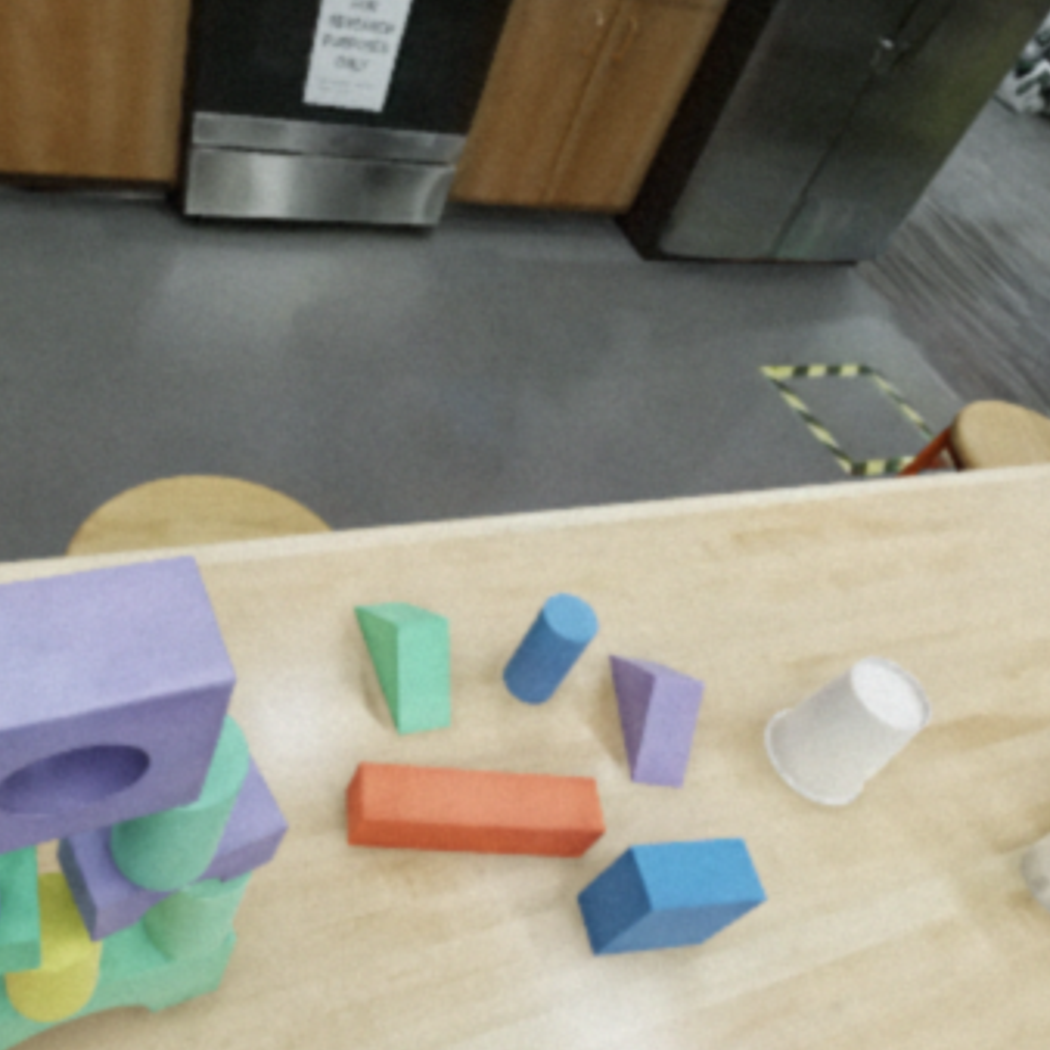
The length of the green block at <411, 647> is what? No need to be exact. 9 centimetres.
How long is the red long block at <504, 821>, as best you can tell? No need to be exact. 16 centimetres.
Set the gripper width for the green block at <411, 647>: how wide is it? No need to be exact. 5 centimetres.
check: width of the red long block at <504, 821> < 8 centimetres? Yes.
